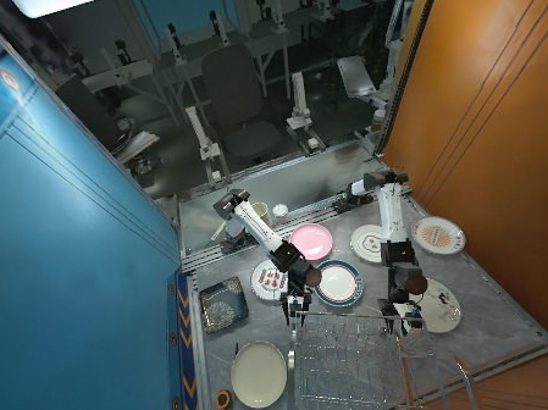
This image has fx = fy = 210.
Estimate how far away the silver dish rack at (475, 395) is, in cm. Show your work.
Actual size ≈ 32.3 cm
Edges: (288, 383), (479, 394)
Apparent size = √((479 - 288)² + (394 - 383)²) = 191 px
Distance = focal length · actual size / apparent size = 210 · 32.3 / 191 = 35.5 cm
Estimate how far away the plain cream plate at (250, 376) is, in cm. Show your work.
Actual size ≈ 20.0 cm
Edges: (230, 374), (286, 374)
Apparent size = 286 - 230 = 56 px
Distance = focal length · actual size / apparent size = 210 · 20.0 / 56 = 75.0 cm
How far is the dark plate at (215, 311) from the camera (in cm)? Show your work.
Actual size ≈ 19.5 cm
Edges: (201, 312), (245, 297)
Apparent size = √((245 - 201)² + (312 - 297)²) = 46 px
Distance = focal length · actual size / apparent size = 210 · 19.5 / 46 = 89.0 cm
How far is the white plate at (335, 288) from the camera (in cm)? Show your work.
Actual size ≈ 19.3 cm
Edges: (338, 260), (338, 306)
Apparent size = 306 - 260 = 46 px
Distance = focal length · actual size / apparent size = 210 · 19.3 / 46 = 88.1 cm
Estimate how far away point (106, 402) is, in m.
0.45
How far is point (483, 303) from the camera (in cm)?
76.9
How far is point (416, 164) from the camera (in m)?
1.01
